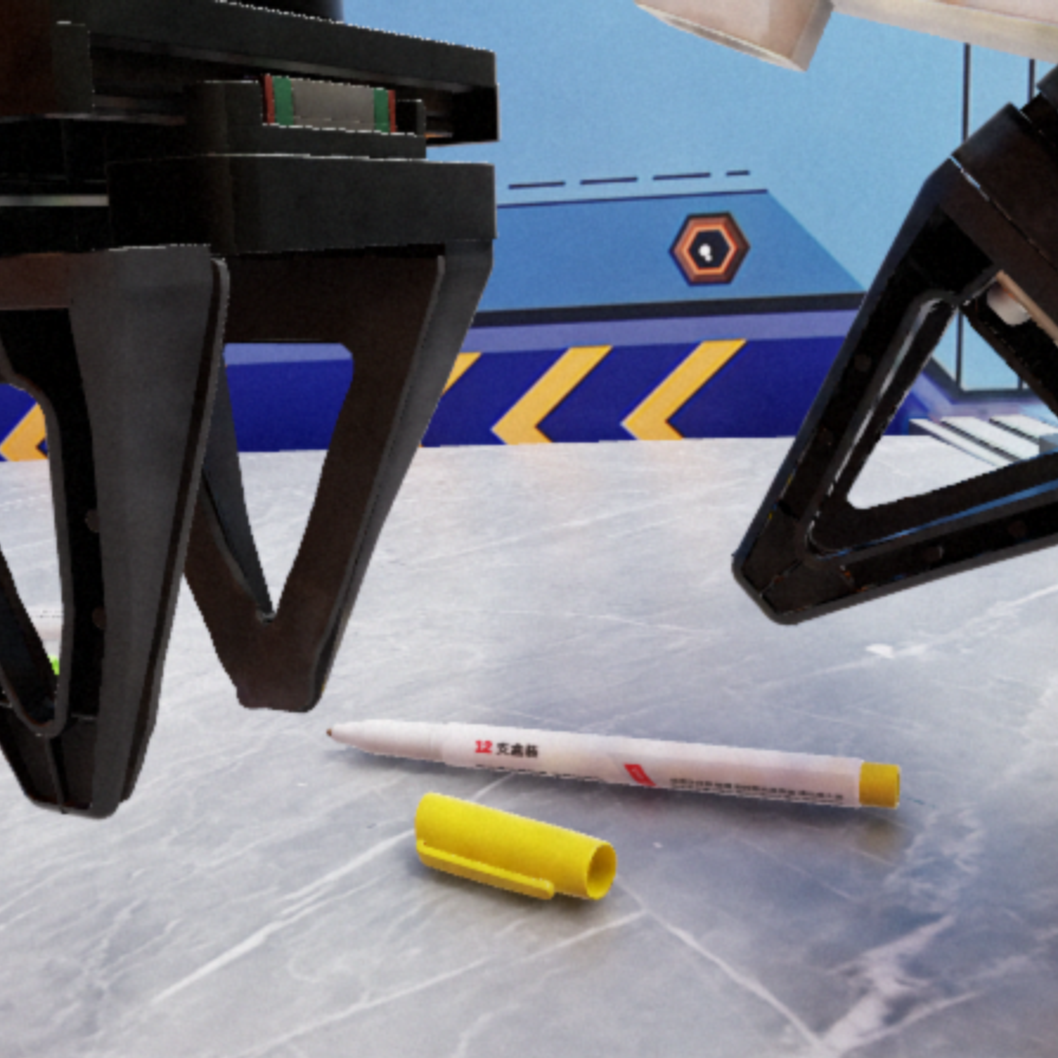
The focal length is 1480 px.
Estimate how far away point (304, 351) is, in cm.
95.8
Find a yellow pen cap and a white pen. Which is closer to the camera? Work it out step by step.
Yellow pen cap: pixel (514, 855), depth ~ 27.3 cm
White pen: pixel (630, 758), depth ~ 32.0 cm
Comparison: 27.3 < 32.0
Closer: yellow pen cap
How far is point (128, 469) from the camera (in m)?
0.168
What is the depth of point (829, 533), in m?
0.307
